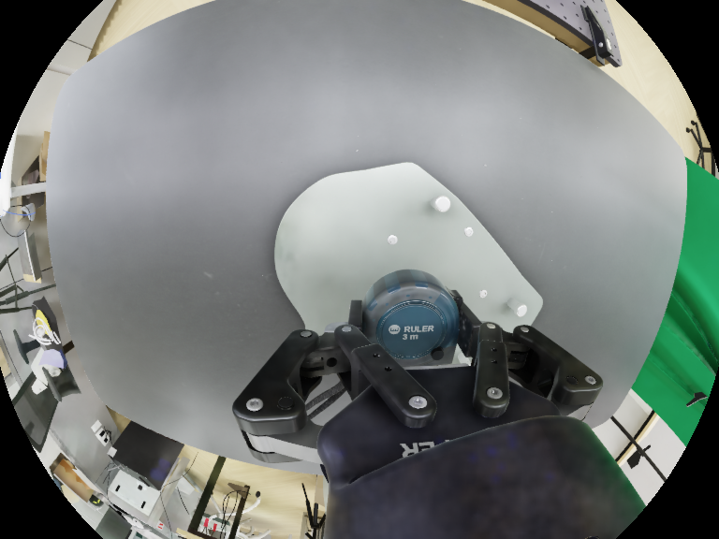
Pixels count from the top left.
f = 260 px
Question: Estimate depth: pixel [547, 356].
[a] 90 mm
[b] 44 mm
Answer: a

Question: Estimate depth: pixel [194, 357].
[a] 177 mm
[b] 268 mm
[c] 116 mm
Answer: b

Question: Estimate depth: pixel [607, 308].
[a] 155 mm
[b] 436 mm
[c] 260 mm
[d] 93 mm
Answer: c

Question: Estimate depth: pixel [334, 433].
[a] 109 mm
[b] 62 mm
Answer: b

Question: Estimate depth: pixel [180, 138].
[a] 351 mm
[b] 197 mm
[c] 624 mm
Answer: b

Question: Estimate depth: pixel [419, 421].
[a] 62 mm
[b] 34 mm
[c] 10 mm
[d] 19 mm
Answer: a

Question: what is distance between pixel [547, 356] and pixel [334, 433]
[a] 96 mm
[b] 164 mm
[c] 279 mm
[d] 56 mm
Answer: a

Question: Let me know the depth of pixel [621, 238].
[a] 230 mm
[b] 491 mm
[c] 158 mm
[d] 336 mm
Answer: a

